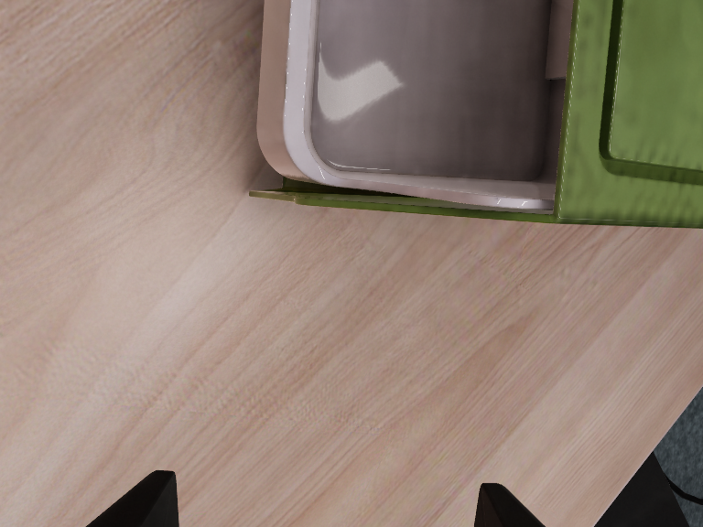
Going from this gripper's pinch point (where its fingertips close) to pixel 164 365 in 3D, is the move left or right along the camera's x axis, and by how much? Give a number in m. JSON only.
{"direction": "left", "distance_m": 0.059}

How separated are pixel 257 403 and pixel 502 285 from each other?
0.122 metres

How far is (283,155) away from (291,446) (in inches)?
5.02

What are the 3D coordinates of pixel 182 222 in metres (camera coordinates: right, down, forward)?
(-0.056, -0.013, 0.259)

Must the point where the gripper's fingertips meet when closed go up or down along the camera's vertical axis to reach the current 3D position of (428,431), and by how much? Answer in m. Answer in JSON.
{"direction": "down", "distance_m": 0.035}

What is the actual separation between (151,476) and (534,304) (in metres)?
0.271

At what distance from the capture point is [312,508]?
0.301 metres

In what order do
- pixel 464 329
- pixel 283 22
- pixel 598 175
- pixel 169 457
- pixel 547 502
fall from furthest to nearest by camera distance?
pixel 547 502, pixel 464 329, pixel 169 457, pixel 283 22, pixel 598 175

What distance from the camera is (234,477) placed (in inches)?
11.07

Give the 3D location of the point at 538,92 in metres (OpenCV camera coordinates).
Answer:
(0.076, -0.070, 0.322)

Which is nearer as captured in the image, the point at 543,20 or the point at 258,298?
the point at 258,298

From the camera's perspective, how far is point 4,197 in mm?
229

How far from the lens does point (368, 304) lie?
0.303 m

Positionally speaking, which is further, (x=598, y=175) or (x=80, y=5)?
(x=80, y=5)

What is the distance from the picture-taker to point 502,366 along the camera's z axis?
346 millimetres

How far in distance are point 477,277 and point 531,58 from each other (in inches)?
3.62

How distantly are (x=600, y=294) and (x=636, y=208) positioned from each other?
0.649 feet

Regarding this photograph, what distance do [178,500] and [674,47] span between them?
0.207 metres

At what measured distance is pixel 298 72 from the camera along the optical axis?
0.666 feet

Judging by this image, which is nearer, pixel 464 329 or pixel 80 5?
pixel 80 5

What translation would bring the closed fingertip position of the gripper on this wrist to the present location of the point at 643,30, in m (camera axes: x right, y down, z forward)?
(0.070, -0.088, 0.069)

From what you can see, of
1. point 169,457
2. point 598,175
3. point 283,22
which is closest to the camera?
point 598,175

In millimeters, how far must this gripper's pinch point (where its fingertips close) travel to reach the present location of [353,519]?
212

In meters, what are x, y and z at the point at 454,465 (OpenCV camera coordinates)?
(0.044, 0.086, 0.338)

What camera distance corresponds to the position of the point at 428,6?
28.7 cm

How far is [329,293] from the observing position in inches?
11.55

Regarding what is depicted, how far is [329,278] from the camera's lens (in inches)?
11.52
